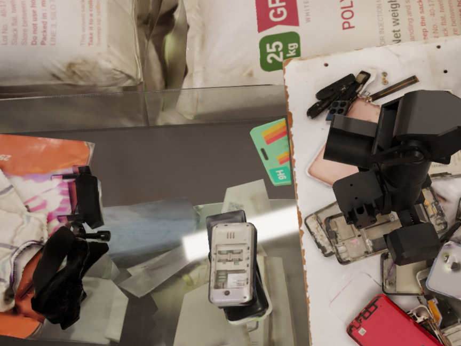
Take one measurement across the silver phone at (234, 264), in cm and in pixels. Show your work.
Physical size ≈ 6.5 cm
Endpoints: (210, 263), (256, 265)
Apparent size = sqrt((256 - 210)^2 + (265 - 263)^2) = 46 px
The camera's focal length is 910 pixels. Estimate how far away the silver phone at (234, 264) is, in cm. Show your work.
Distance = focal length * physical size / apparent size = 910 * 6.5 / 46 = 128.6 cm
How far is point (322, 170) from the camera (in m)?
1.373
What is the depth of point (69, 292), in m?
1.323
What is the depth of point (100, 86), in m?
2.076
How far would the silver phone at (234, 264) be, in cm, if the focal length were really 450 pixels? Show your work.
Distance = focal length * physical size / apparent size = 450 * 6.5 / 46 = 63.6 cm
